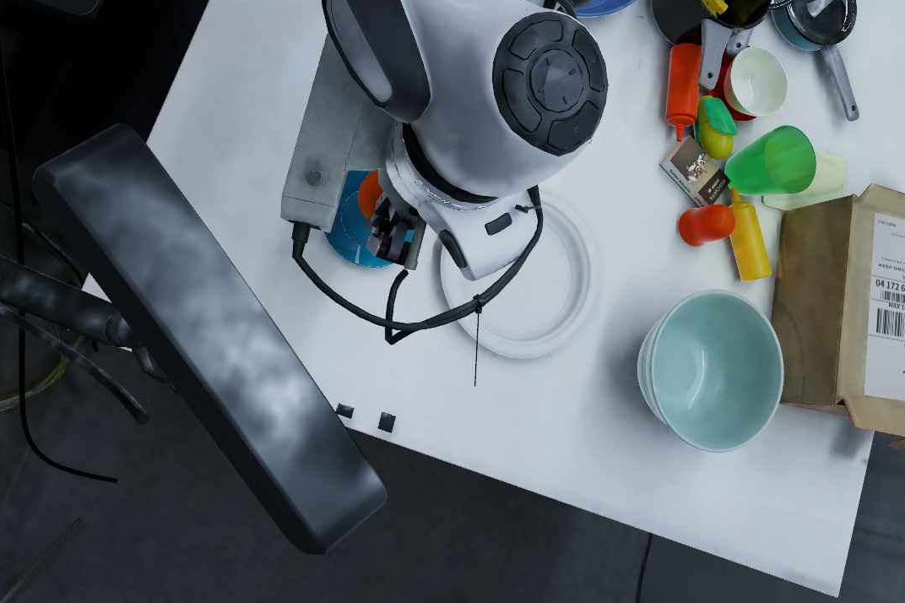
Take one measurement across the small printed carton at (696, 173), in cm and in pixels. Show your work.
Real size ≈ 7.8 cm
Edge pixels: (672, 148), (718, 197)
Size in the image = sqrt((718 - 672)^2 + (197 - 148)^2) = 67 px
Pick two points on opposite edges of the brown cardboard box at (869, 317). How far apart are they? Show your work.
Real size ≈ 27.1 cm
Edge pixels: (863, 428), (877, 184)
Size in the image = sqrt((877 - 863)^2 + (428 - 184)^2) = 244 px
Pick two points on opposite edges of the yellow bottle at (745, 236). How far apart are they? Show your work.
Real size ≈ 11.1 cm
Edge pixels: (733, 187), (757, 279)
Size in the image = sqrt((757 - 733)^2 + (279 - 187)^2) = 95 px
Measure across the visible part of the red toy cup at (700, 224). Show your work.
Real size ≈ 6.5 cm
Edge pixels: (679, 232), (734, 214)
Size in the image = sqrt((734 - 679)^2 + (232 - 214)^2) = 58 px
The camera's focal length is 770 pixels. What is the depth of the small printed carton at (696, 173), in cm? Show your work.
Distance from the camera = focal length * real size / size in the image = 770 * 7.8 / 67 = 89.6 cm
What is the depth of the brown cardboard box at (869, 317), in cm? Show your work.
Distance from the camera = focal length * real size / size in the image = 770 * 27.1 / 244 = 85.5 cm
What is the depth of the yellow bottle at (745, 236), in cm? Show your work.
Distance from the camera = focal length * real size / size in the image = 770 * 11.1 / 95 = 90.0 cm
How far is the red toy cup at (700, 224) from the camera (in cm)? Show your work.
Distance from the camera = focal length * real size / size in the image = 770 * 6.5 / 58 = 86.3 cm
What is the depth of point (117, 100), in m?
1.392
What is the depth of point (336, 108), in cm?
52.1
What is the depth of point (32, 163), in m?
1.335
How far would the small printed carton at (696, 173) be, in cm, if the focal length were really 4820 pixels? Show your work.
Distance from the camera = focal length * real size / size in the image = 4820 * 7.8 / 67 = 561.1 cm
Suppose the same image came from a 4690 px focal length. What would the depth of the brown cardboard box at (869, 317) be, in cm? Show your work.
Distance from the camera = focal length * real size / size in the image = 4690 * 27.1 / 244 = 520.9 cm
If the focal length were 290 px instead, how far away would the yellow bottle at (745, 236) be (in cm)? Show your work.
Distance from the camera = focal length * real size / size in the image = 290 * 11.1 / 95 = 33.9 cm
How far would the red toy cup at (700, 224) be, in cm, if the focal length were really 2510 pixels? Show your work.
Distance from the camera = focal length * real size / size in the image = 2510 * 6.5 / 58 = 281.3 cm
